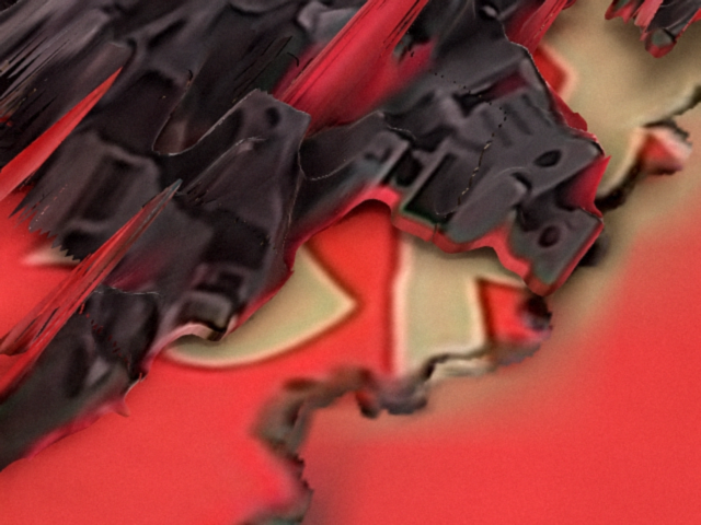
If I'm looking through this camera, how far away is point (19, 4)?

~54.7 cm

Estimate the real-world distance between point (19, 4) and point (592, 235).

~15.7 cm

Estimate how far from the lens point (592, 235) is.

~48.0 cm

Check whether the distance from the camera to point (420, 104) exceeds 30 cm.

yes

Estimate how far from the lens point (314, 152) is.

~51.9 cm

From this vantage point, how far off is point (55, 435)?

~50.6 cm

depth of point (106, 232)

~52.3 cm

